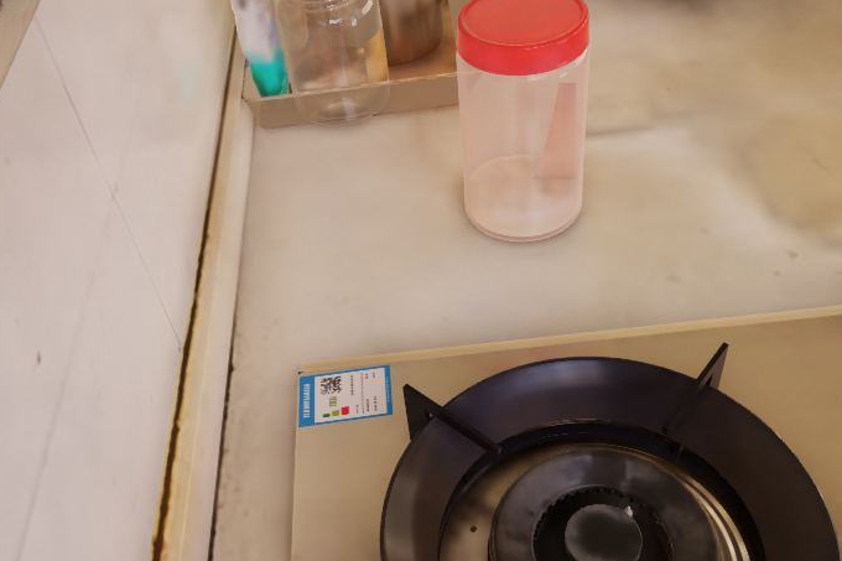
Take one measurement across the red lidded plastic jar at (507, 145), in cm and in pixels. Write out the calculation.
Real size ≈ 9.5 cm
Edges: (461, 148), (584, 141)
Apparent size = √((584 - 461)² + (148 - 141)²) = 123 px
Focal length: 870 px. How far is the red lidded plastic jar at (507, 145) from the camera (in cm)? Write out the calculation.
Depth = focal length × real size / apparent size = 870 × 9.5 / 123 = 67.2 cm
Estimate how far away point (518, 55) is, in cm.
60.3
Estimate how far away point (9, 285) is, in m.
0.379
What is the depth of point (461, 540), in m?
0.535
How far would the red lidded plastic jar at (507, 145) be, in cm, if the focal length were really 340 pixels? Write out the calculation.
Depth = focal length × real size / apparent size = 340 × 9.5 / 123 = 26.3 cm
